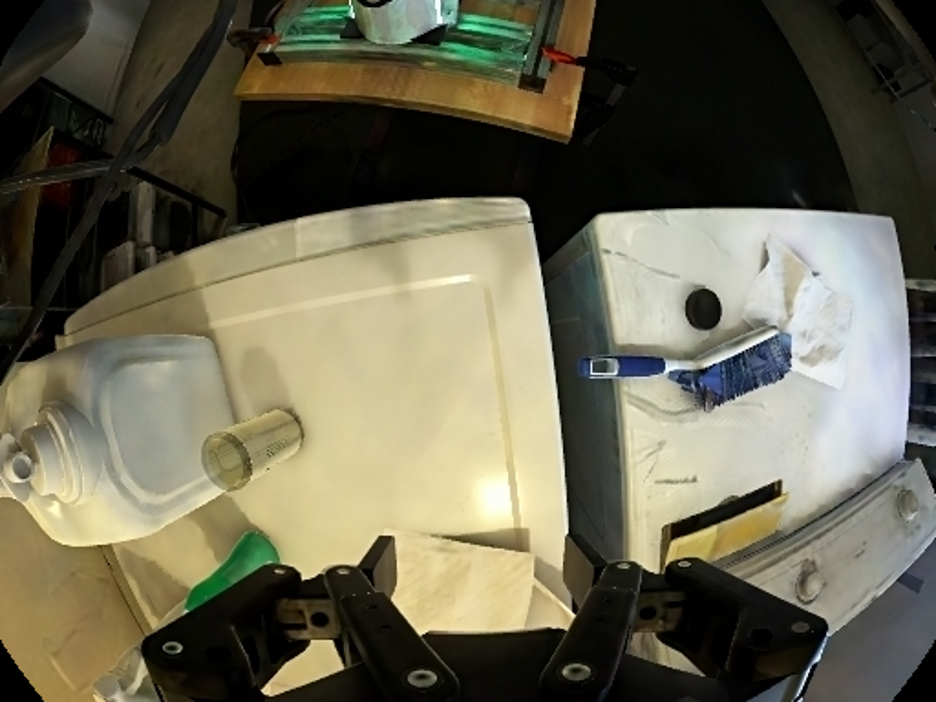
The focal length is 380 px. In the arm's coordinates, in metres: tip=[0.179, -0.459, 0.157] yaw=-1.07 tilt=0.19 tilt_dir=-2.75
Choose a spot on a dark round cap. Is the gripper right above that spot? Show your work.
Dark round cap: pixel (710, 309)
Spot straight below the gripper: (478, 436)
Error right in the picture ~ 0.283 m
Error up in the picture ~ 0.124 m
Picture right, in the arm's axes = (cos(yaw), sin(yaw)) = (cos(-1.07), sin(-1.07)) = (0.480, -0.877)
Picture up, in the arm's axes = (-sin(yaw), cos(yaw)) = (0.877, 0.480)
Move = error right * picture right + error up * picture up = 0.283 * (0.480, -0.877) + 0.124 * (0.877, 0.480) = (0.245, -0.189) m
New position = tip + move = (0.179, -0.459) + (0.245, -0.189) = (0.424, -0.648) m
Distance to move = sqrt(0.245**2 + (-0.189)**2) = 0.309 m
Lined up (within 0.02 m)? 0.309 >= 0.02, so no
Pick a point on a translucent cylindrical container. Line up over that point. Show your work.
Translucent cylindrical container: pixel (267, 434)
Spot straight below the gripper: (478, 436)
Error right in the picture ~ -0.171 m
Error up in the picture ~ 0.012 m
Picture right, in the arm's axes = (cos(yaw), sin(yaw)) = (cos(-1.07), sin(-1.07)) = (0.480, -0.877)
Picture up, in the arm's axes = (-sin(yaw), cos(yaw)) = (0.877, 0.480)
Move = error right * picture right + error up * picture up = -0.171 * (0.480, -0.877) + 0.012 * (0.877, 0.480) = (-0.072, 0.156) m
New position = tip + move = (0.179, -0.459) + (-0.072, 0.156) = (0.107, -0.303) m
Distance to move = sqrt((-0.072)**2 + 0.156**2) = 0.172 m
Already lined up (within 0.02 m)? 0.172 >= 0.02, so no
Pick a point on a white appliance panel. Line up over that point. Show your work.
White appliance panel: pixel (351, 233)
Spot straight below the gripper: (478, 436)
Error right in the picture ~ -0.116 m
Error up in the picture ~ 0.186 m
Picture right, in the arm's axes = (cos(yaw), sin(yaw)) = (cos(-1.07), sin(-1.07)) = (0.480, -0.877)
Picture up, in the arm's axes = (-sin(yaw), cos(yaw)) = (0.877, 0.480)
Move = error right * picture right + error up * picture up = -0.116 * (0.480, -0.877) + 0.186 * (0.877, 0.480) = (0.107, 0.191) m
New position = tip + move = (0.179, -0.459) + (0.107, 0.191) = (0.286, -0.268) m
Distance to move = sqrt(0.107**2 + 0.191**2) = 0.219 m
Already lined up (within 0.02 m)? 0.219 >= 0.02, so no
